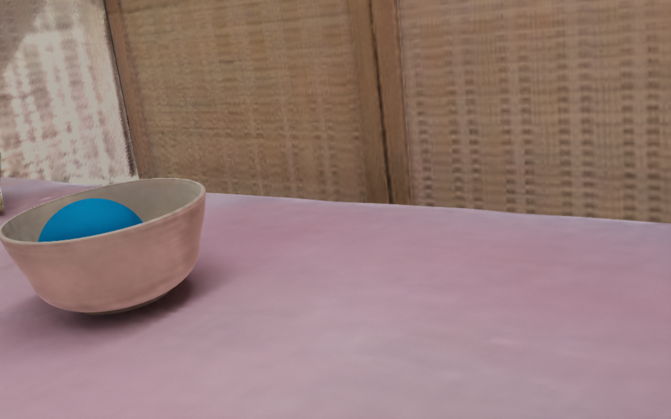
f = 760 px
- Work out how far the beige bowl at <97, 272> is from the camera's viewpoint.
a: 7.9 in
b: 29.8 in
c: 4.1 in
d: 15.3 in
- d
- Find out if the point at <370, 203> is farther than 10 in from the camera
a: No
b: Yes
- b
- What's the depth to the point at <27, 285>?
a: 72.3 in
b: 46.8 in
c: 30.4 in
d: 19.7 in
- d
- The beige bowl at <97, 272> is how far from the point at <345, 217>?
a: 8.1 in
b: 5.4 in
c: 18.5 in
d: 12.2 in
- a
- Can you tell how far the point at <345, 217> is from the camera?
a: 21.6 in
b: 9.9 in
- a
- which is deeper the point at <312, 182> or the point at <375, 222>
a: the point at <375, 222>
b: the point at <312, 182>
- b
